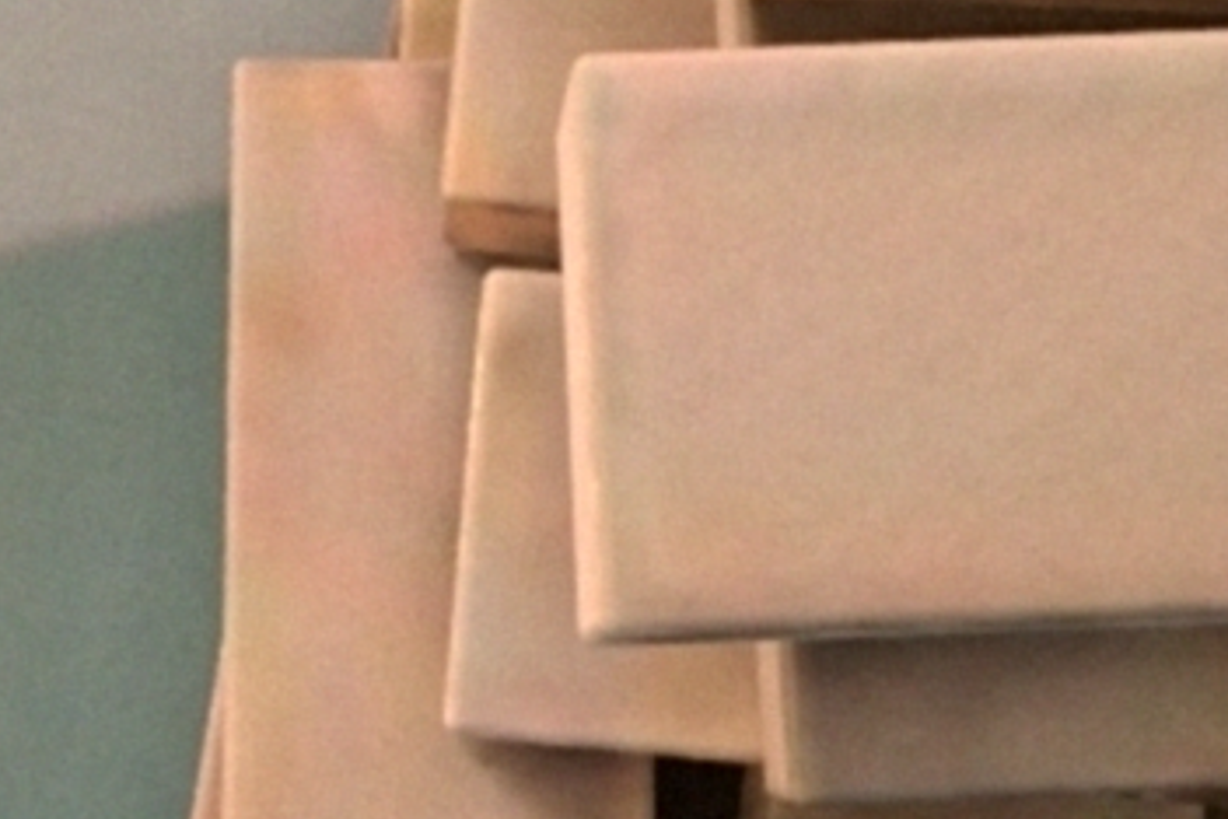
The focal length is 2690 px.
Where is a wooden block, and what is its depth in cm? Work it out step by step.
Position in the image: (851, 246)
Edges: (1157, 32), (1180, 625)
Size in the image = sqrt((1180 - 1157)^2 + (625 - 32)^2) = 593 px
Physical size ≈ 2.5 cm
Distance = focal length * physical size / size in the image = 2690 * 2.5 / 593 = 11.3 cm
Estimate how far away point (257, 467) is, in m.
0.156
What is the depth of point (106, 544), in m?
0.201
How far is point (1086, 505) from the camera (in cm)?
11.1
